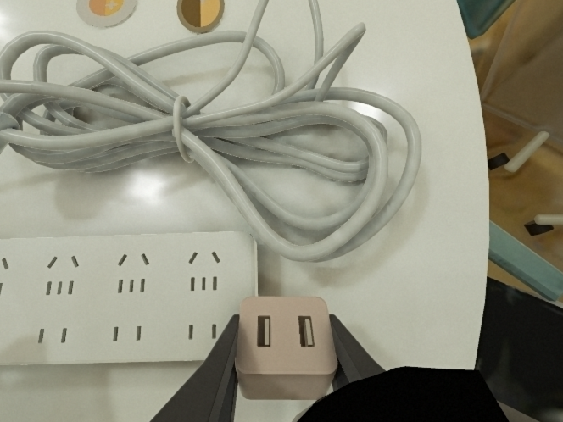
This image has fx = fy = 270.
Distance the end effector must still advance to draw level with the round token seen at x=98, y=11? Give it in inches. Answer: 7.9
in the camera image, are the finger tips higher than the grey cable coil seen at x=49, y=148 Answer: no
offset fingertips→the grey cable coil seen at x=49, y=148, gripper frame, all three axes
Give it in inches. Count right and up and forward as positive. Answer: (-5.0, 2.6, 2.4)
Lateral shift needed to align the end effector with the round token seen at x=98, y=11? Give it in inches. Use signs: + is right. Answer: -6.2
